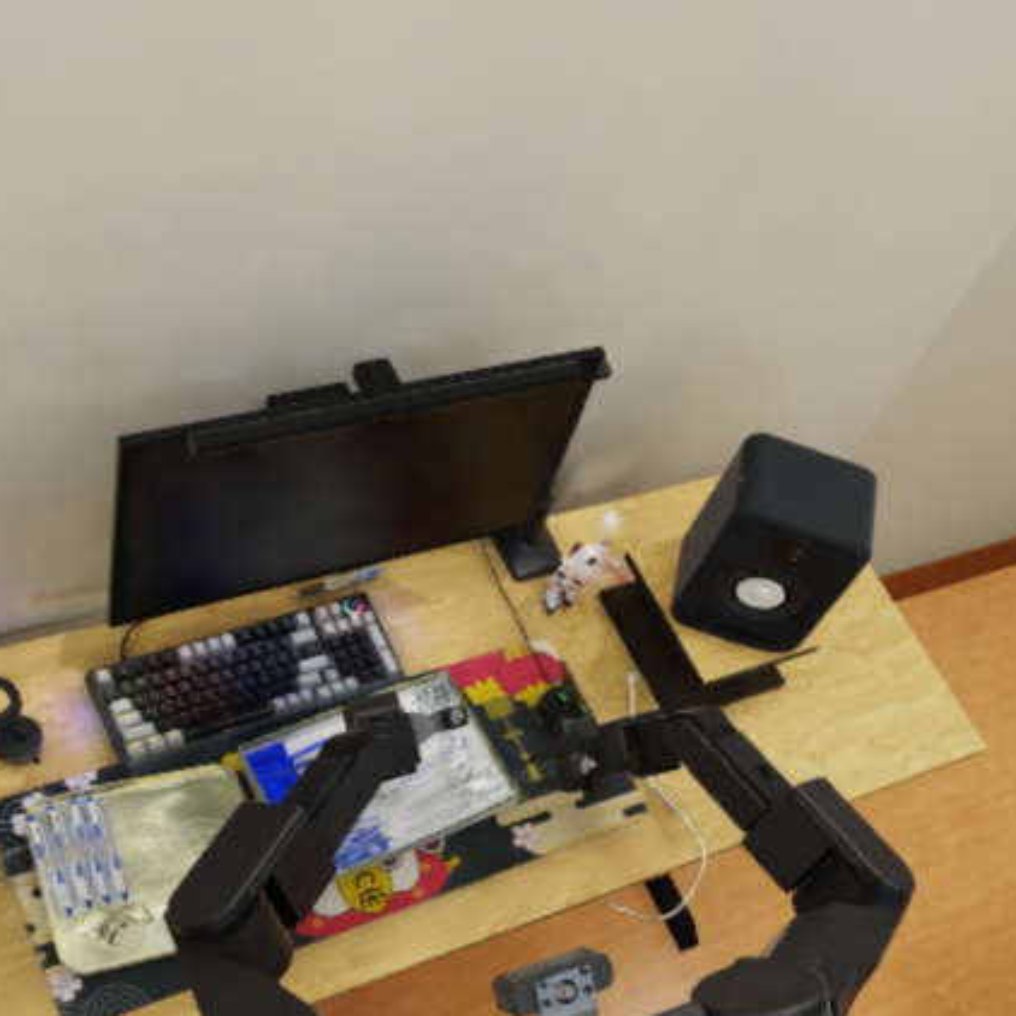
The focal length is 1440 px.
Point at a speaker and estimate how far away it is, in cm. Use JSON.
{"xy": [776, 588], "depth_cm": 183.7}
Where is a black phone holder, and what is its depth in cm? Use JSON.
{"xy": [13, 742], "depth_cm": 170.9}
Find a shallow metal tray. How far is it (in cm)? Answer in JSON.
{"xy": [150, 841], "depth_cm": 171.4}
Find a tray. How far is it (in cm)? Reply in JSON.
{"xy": [477, 749], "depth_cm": 189.4}
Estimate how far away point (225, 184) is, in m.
1.358
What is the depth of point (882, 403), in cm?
239.8
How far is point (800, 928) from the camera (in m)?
1.415
